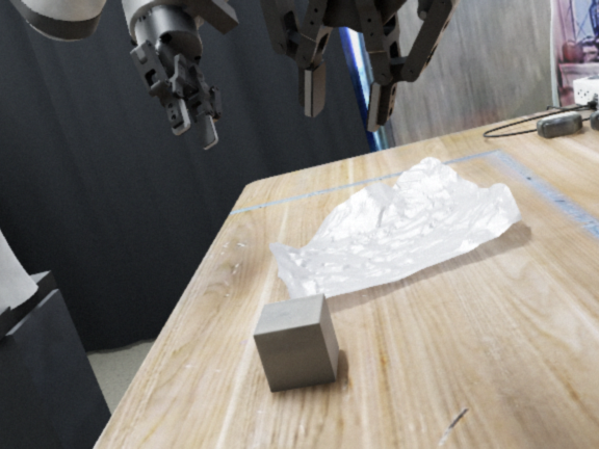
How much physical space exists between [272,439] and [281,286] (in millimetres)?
271

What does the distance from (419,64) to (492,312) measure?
231 mm

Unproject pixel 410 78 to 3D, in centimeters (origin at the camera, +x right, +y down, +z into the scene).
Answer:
(7.2, -9.5, 39.1)

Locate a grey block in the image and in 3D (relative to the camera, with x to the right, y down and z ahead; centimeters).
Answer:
(296, 332), at (-0.2, 8.1, 45.7)

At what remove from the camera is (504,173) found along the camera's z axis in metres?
0.862

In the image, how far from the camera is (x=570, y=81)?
4.183 feet

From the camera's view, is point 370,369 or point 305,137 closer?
point 370,369

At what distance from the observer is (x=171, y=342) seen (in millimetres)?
617

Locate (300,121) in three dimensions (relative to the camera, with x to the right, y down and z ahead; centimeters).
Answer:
(0.2, -40.3, 235.5)

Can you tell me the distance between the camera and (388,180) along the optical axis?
98.9 centimetres

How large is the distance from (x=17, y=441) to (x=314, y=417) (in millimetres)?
573

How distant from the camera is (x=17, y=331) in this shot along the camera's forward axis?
0.781 metres

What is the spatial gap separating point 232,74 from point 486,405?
2050mm

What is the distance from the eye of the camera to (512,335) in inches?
18.36

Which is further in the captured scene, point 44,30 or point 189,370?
point 44,30

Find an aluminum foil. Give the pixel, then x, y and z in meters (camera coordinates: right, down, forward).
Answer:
(421, 211), at (0.152, -0.016, 0.749)

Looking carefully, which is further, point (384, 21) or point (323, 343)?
point (323, 343)

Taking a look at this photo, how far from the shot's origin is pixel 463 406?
1.316 feet

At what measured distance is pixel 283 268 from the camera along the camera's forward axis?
2.051 ft
